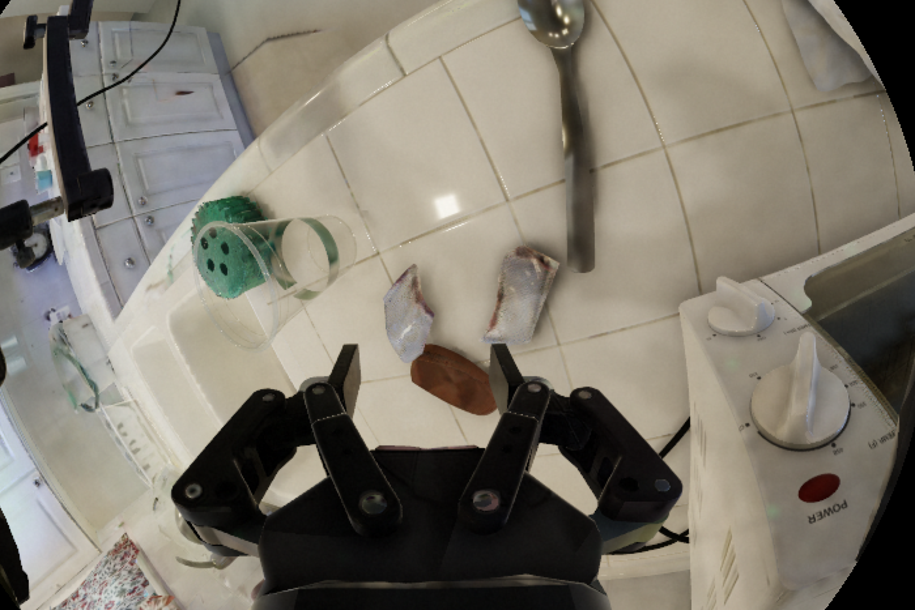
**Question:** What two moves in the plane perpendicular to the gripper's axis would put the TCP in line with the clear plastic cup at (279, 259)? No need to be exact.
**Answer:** Roughly 3in to the left and 2in up.

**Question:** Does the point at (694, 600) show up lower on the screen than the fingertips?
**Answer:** Yes.

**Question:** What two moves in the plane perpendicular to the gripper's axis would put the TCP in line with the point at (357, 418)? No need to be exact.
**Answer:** Roughly 3in to the left and 7in down.

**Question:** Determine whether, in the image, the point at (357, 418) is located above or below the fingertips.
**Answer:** The point at (357, 418) appears below the fingertips in the image.

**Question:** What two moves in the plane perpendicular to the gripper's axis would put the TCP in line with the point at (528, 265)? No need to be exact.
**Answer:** Roughly 3in to the right and 1in up.

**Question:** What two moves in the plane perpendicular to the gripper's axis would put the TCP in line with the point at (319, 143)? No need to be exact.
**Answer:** Roughly 3in to the left and 5in up.

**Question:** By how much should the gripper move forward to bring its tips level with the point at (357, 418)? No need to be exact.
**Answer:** I'd say 6in.

